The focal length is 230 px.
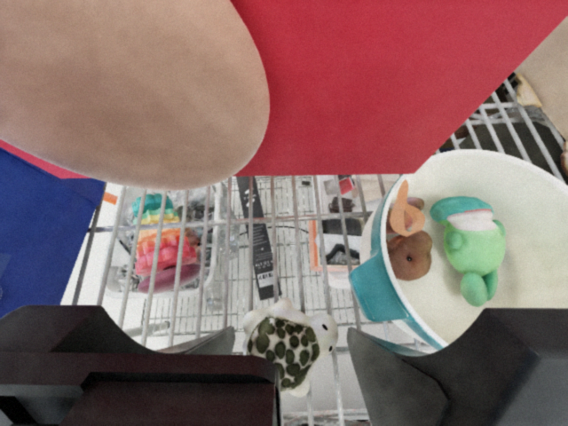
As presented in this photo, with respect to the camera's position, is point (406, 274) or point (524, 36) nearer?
point (524, 36)

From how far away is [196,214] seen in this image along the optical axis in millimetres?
692

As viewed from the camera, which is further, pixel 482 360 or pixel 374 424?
pixel 374 424

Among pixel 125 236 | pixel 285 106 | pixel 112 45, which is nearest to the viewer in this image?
pixel 112 45

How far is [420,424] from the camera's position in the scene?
6.9cm

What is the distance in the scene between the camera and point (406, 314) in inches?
4.54

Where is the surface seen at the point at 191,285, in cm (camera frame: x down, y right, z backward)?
(21.2, -27.1, -66.2)

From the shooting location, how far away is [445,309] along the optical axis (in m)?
0.166

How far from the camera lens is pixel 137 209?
0.602 meters

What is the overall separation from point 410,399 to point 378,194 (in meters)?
0.595

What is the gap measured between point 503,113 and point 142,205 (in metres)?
0.367

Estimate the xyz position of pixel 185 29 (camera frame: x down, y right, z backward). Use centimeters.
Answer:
(-1.3, -0.7, -1.6)

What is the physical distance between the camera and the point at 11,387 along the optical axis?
0.034m

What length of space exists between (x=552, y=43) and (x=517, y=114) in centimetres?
99.8

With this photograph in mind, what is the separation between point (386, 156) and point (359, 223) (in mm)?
525

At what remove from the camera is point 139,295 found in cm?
60.6

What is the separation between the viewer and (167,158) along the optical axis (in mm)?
24
